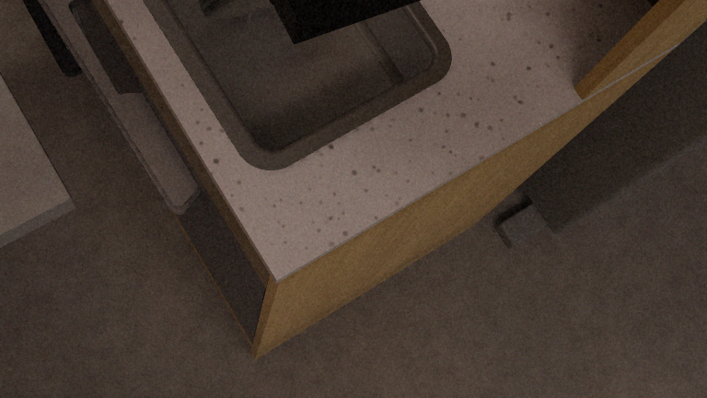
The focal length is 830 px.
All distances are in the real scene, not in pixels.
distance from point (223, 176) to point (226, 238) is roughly 0.5 feet
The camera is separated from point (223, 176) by 2.0 feet.
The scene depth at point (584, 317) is 4.1 feet.
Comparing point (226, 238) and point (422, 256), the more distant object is point (422, 256).
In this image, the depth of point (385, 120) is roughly 2.1 feet.
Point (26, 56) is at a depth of 4.0 feet.
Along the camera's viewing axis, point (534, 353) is 4.0 feet out.
